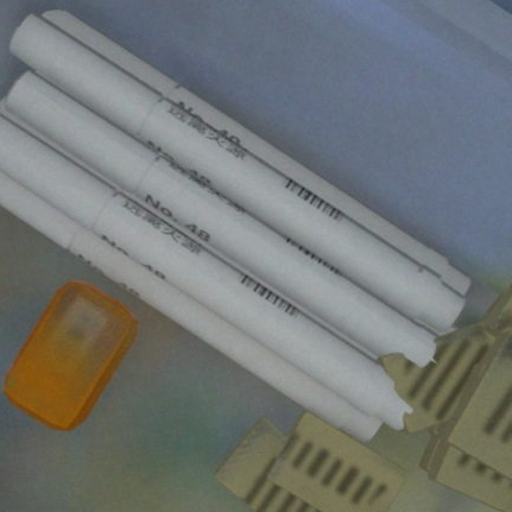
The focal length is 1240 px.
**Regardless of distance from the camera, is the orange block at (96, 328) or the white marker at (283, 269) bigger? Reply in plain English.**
the white marker

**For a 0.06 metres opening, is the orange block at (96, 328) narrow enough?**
yes

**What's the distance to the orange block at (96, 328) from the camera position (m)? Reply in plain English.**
Around 0.32 metres.

